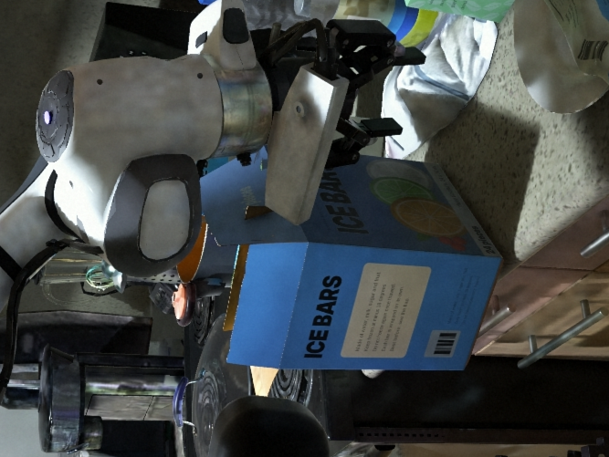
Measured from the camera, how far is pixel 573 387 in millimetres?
1568

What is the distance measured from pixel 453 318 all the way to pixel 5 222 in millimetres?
454

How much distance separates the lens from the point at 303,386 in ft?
5.07

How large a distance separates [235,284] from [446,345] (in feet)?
0.74

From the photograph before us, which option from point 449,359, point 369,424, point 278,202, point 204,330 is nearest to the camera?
point 278,202

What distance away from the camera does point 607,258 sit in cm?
123.5

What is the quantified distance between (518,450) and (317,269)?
23.89 inches

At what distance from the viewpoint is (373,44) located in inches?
38.46

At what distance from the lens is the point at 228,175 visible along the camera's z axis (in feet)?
3.95

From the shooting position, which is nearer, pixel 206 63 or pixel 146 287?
pixel 206 63

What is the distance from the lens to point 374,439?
1445 mm

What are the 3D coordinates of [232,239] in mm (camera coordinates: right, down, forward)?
(-68, 10, 1058)

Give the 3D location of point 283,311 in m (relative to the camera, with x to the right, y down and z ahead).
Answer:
(-0.020, 0.080, 1.090)

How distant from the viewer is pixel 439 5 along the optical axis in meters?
1.14

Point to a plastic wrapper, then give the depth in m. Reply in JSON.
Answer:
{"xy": [600, 36], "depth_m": 0.901}

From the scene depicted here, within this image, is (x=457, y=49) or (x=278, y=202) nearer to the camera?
(x=278, y=202)

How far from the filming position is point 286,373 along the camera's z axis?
5.249ft

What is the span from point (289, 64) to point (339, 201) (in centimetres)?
22.9
